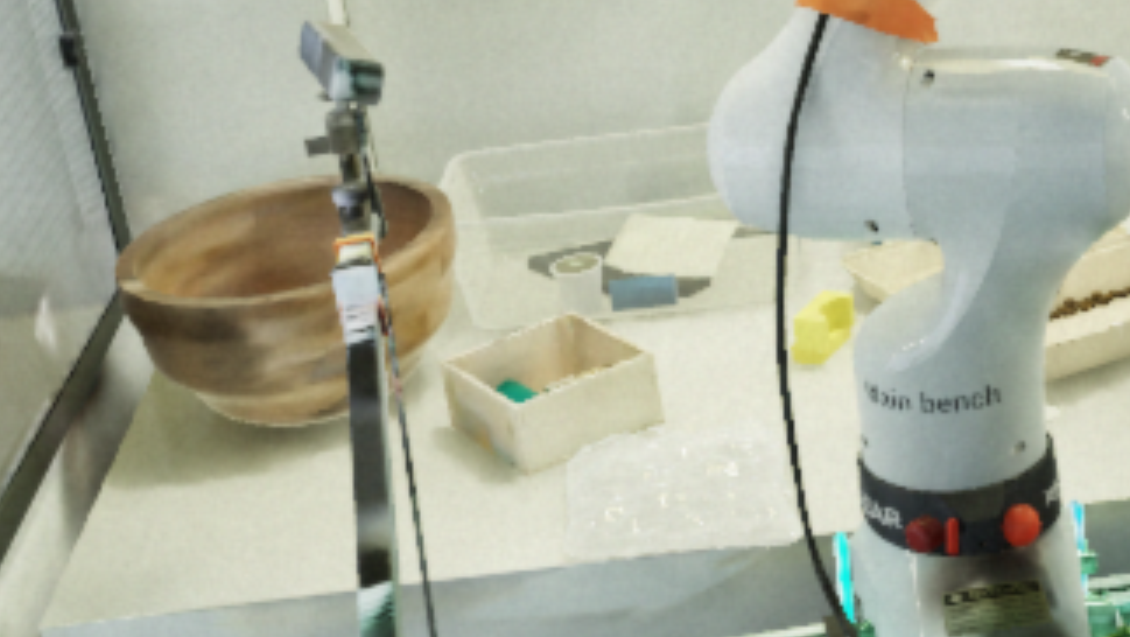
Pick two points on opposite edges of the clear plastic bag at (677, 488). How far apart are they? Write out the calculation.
Physical size ≈ 16.7 cm
Edges: (567, 497), (783, 481)
Size in the image = sqrt((783 - 567)^2 + (497 - 481)^2) = 217 px
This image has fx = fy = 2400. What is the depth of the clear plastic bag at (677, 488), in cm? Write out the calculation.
Distance = focal length * physical size / size in the image = 2400 * 16.7 / 217 = 184.7 cm
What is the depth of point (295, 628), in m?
1.83
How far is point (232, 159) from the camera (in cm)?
236.2
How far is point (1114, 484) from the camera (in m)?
1.78
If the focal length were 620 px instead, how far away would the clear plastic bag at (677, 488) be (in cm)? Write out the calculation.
Distance = focal length * physical size / size in the image = 620 * 16.7 / 217 = 47.7 cm
